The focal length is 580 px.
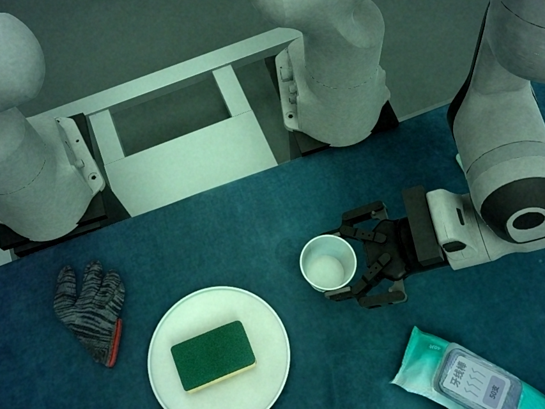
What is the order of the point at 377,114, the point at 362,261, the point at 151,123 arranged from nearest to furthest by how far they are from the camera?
the point at 362,261 → the point at 377,114 → the point at 151,123

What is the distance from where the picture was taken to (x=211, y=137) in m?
1.60

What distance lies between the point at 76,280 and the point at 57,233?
8.1 centimetres

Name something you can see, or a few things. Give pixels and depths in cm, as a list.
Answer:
- white paper cup [330,263]: 83.1 cm

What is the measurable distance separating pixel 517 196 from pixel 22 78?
529 millimetres

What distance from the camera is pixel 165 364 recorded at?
0.82m

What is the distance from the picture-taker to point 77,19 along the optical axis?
6.686 ft

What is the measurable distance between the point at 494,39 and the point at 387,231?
0.35 m

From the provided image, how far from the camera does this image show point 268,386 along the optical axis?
0.80 meters

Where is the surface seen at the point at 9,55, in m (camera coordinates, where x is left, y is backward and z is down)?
(0.271, -0.597, -0.154)

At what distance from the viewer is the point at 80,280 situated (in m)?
0.89

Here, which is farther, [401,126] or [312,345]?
[401,126]

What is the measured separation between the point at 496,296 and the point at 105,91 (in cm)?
126.6

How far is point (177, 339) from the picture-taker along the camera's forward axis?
0.84 m

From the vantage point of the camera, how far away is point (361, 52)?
0.75 m

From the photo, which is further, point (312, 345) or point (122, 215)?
point (122, 215)

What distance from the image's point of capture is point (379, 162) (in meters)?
0.94

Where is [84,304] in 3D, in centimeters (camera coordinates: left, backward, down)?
(28.0, -86.0, 14.9)
